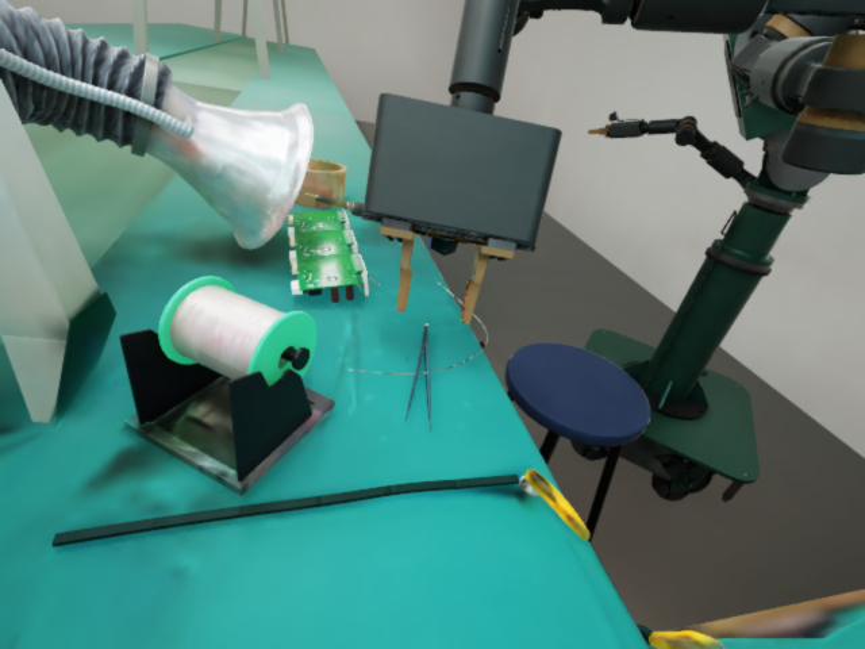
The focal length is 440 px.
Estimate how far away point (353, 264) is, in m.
0.459
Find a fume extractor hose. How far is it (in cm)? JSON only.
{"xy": [61, 95], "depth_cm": 33.1}
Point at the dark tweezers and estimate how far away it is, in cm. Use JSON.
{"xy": [426, 335], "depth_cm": 40.3}
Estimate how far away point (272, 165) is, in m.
0.409
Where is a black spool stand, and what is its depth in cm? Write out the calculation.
Pixel: (237, 436)
Edges: (121, 348), (291, 448)
Size in pixels = sqrt((291 - 121)**2 + (448 - 348)**2) = 197 px
Real size ~ 11.0 cm
Distance = focal length * real size / size in pixels = 440 * 11.0 / 197 = 24.6 cm
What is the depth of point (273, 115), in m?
0.433
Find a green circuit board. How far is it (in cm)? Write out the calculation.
Pixel: (330, 242)
Edges: (289, 258), (362, 254)
Size in pixels = sqrt((362 - 289)**2 + (258 - 254)**2) = 73 px
Real size ~ 7.8 cm
Distance = focal length * real size / size in pixels = 440 * 7.8 / 73 = 47.0 cm
